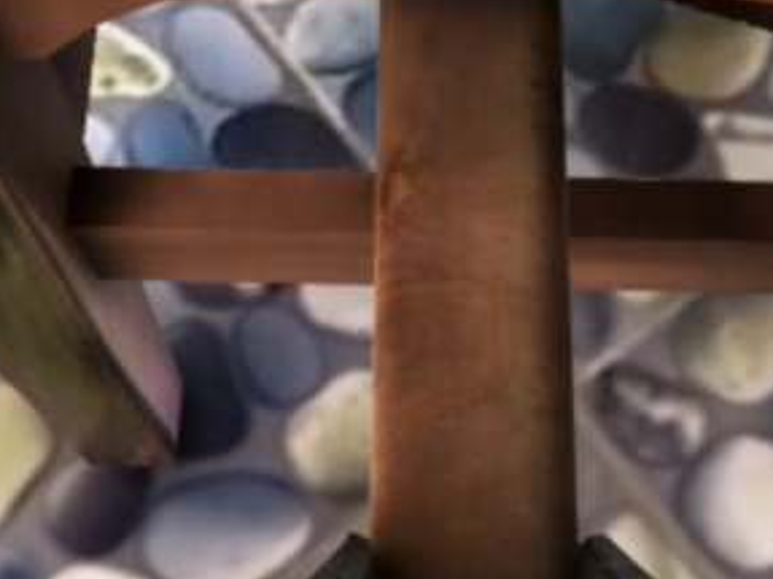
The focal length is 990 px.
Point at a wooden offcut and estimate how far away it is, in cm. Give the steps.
Pixel: (510, 424)
Opposite edges: (374, 322), (570, 316)
Apparent span = sqrt((570 - 374)^2 + (322 - 316)^2) = 196 px
Actual span ≈ 2.9 cm
Depth = focal length * actual span / apparent span = 990 * 2.9 / 196 = 14.6 cm
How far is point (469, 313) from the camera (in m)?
0.142
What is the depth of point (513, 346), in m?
0.141
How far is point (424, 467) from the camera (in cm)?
13.7
